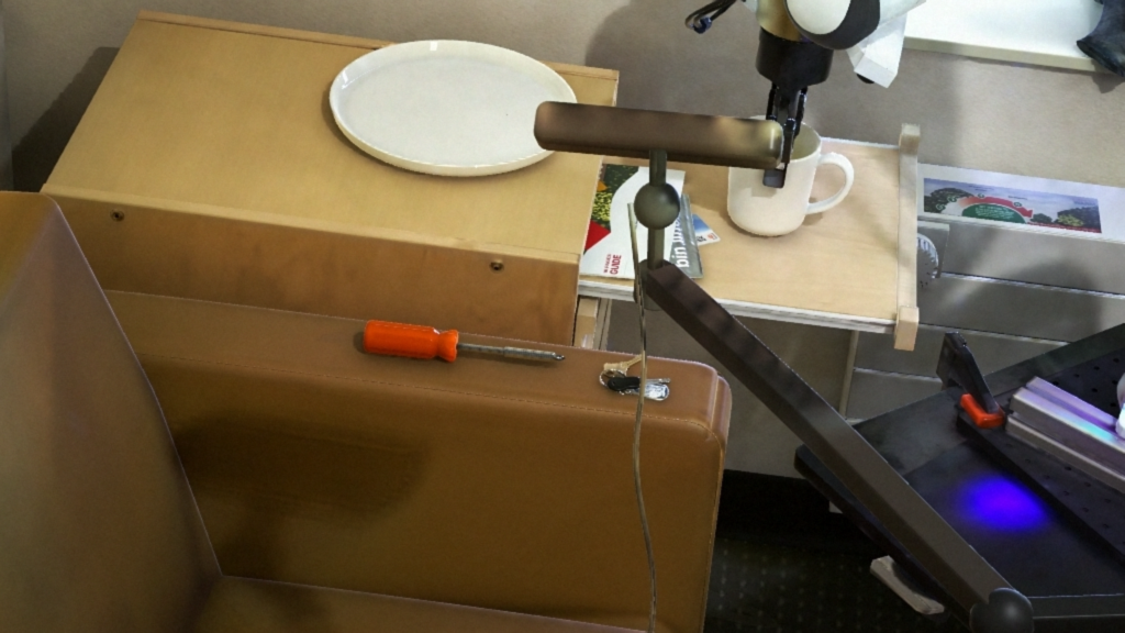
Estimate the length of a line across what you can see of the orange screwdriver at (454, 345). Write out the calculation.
True size ≈ 19.0 cm
Opposite edges: (363, 335), (564, 357)
Size in the image = √((564 − 363)² + (357 − 335)²) = 202 px
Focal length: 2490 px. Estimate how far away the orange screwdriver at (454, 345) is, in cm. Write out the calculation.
Distance = focal length × true size ÷ size in the image = 2490 × 19.0 ÷ 202 = 234.2 cm
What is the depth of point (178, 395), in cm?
236.2
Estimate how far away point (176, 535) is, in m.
2.367
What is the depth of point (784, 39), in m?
2.397
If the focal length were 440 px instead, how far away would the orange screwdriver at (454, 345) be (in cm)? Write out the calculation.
Distance = focal length × true size ÷ size in the image = 440 × 19.0 ÷ 202 = 41.4 cm
